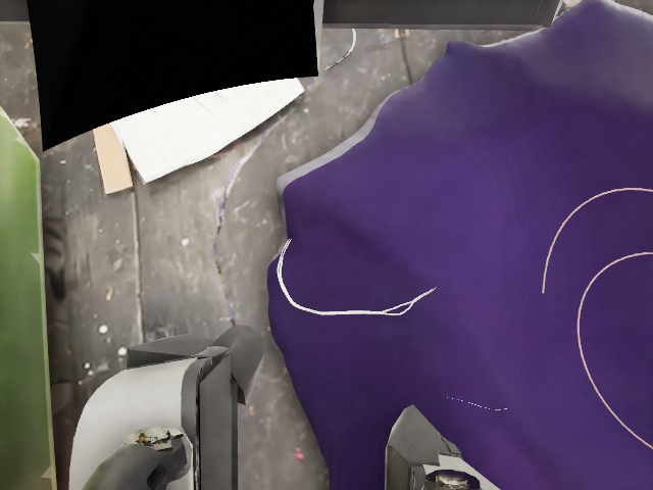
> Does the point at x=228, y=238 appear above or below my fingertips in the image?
The point at x=228, y=238 appears above the fingertips in the image.
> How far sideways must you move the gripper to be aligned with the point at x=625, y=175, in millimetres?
Just about 92 millimetres right.
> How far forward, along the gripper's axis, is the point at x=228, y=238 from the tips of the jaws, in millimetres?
About 73 millimetres, forward only.
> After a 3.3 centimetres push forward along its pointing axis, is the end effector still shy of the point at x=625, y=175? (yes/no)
Yes
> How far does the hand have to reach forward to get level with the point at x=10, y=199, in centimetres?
About 4.5 centimetres, forward only.
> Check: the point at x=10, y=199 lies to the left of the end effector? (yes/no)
Yes
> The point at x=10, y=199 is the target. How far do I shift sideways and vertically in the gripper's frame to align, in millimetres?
Move 93 millimetres left and 55 millimetres up.
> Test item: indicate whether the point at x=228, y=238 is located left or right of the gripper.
Easy: left.
